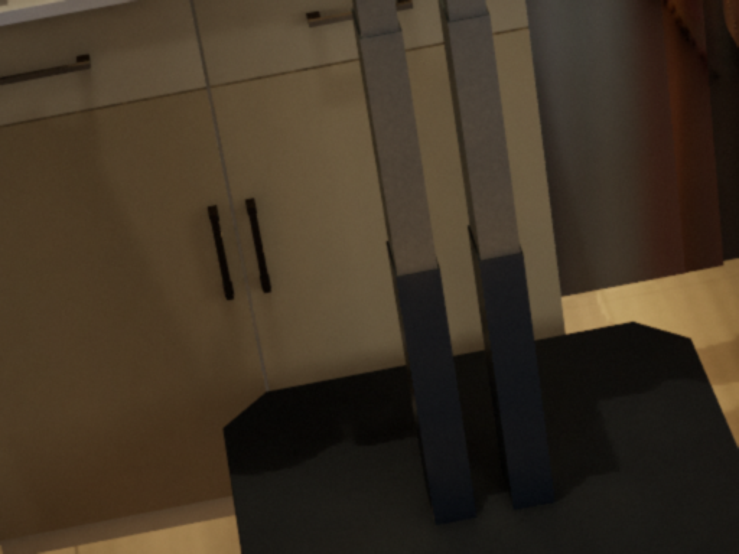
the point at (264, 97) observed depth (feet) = 10.7
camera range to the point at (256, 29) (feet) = 10.6
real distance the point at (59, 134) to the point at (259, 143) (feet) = 0.8
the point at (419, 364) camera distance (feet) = 9.9
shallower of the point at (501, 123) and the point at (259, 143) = point at (501, 123)
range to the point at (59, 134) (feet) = 10.7
